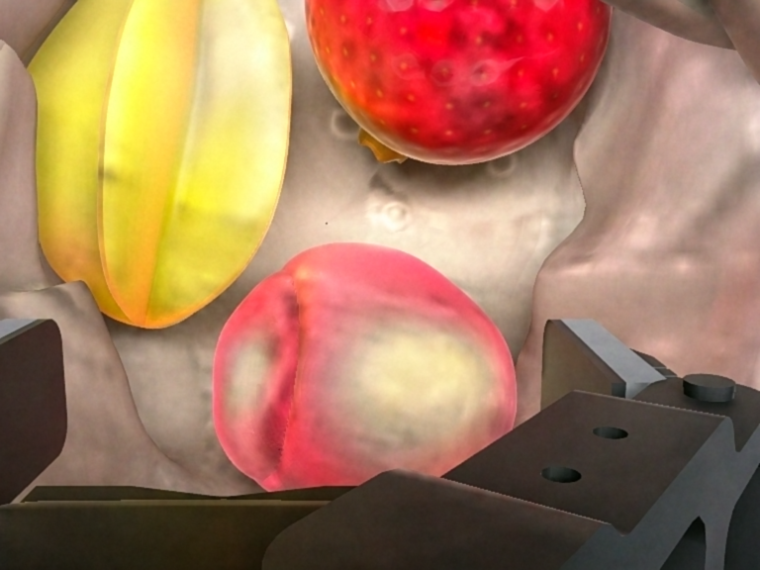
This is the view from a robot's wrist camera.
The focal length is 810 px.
(1) Do the fingers need to come up or go down in the wrist cam's view to aim at the spot at (255, 485)? Tell me briefly.
Solution: Down.
(2) Is the spot at (536, 374) less than 2 inches from the gripper's fingertips? Return a boolean.
Solution: False
(3) Estimate how much forward motion is left before the fingertips come level with the spot at (255, 485). Tell me briefly.
Solution: 3.0 inches.
(4) Lateral shift needed to align the end effector with the spot at (92, 478)? Tell me briefly.
Solution: Roughly 1.9 inches to the left for the spot at (92, 478).
(5) How far is the spot at (92, 478) in front of your fingers, counting only the gripper's forward direction? Tell me briefly.
Solution: 1.3 inches from the fingertips.
(6) By how much, and which way, is the spot at (255, 485) off to the side of the gripper? Tell me briefly.
Solution: Around 0.8 inches to the left.
